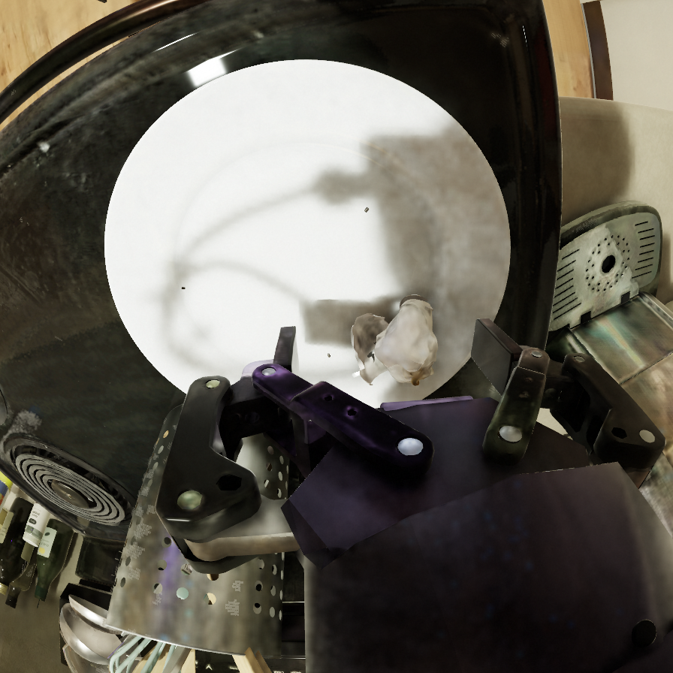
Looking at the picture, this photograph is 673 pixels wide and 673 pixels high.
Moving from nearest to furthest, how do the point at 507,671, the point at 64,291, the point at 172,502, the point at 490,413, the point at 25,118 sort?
the point at 507,671 < the point at 172,502 < the point at 490,413 < the point at 25,118 < the point at 64,291

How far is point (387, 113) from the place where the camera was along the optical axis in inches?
5.10

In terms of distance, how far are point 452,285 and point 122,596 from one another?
267mm

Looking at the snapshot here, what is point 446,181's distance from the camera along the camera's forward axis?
15.1 cm

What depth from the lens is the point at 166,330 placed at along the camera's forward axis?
19.4 centimetres

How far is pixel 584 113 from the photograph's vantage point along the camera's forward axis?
0.177 meters

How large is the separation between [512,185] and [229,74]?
16.3 cm

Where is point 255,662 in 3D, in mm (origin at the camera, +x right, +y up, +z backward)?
(-42, -176, -126)

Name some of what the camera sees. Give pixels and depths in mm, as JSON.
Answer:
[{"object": "dark bottle", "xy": [11, 550], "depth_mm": 419}, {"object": "drip tray", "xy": [599, 255], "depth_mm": 228}, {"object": "wooden spatula", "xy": [248, 671], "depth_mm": 122}]

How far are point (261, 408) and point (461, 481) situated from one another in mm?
68

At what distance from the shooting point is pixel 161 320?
189 millimetres

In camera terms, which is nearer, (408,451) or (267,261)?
(408,451)

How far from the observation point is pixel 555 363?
0.123m

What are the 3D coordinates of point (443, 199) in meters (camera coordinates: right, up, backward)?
(0.053, 0.068, -0.158)

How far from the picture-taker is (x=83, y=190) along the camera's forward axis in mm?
158

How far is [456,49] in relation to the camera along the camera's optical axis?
12.9 cm

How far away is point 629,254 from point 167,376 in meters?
0.383

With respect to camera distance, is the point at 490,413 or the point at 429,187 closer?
the point at 490,413
